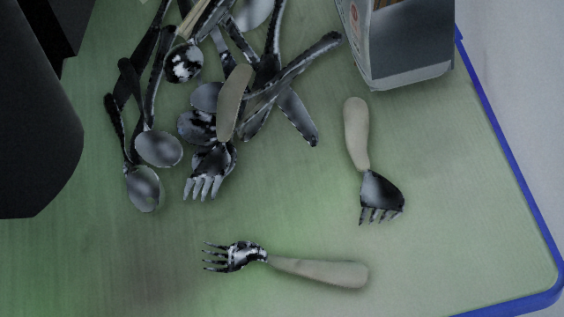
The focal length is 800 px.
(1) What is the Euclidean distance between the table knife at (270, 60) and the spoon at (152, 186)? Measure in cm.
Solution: 17.2cm
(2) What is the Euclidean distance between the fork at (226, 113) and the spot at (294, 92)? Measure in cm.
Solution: 7.1cm
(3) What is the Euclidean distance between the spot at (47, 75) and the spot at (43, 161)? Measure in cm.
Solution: 3.4cm
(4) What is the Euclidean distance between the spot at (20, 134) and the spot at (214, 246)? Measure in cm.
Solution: 39.4cm
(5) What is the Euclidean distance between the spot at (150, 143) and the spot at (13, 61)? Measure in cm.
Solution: 46.0cm
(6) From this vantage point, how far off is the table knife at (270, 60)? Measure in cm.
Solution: 78.7cm
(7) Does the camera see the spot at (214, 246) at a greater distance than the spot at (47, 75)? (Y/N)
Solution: Y
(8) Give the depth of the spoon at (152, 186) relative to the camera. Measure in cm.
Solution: 72.6cm
